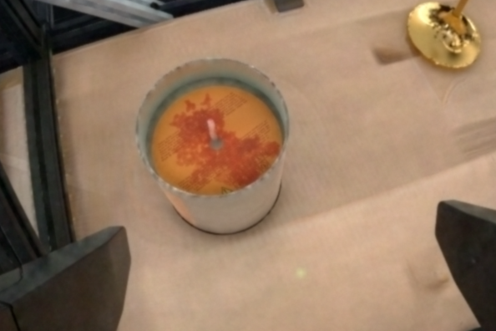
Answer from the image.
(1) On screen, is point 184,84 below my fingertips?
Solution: no
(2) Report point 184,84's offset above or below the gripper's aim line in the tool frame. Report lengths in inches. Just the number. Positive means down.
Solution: -0.9
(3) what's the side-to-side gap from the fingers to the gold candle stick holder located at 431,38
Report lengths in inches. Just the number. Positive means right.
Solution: 5.6
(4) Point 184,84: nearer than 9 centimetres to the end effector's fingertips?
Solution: no
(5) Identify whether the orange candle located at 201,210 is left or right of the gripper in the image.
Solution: left
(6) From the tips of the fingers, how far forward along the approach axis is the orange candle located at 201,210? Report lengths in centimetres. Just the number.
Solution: 10.8
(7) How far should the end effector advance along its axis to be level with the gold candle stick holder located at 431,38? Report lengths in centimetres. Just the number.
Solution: 23.4
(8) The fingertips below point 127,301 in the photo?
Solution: no
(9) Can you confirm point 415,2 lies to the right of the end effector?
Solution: yes
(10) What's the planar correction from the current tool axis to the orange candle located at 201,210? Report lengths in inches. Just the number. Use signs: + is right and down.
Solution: (-1.2, 1.5)
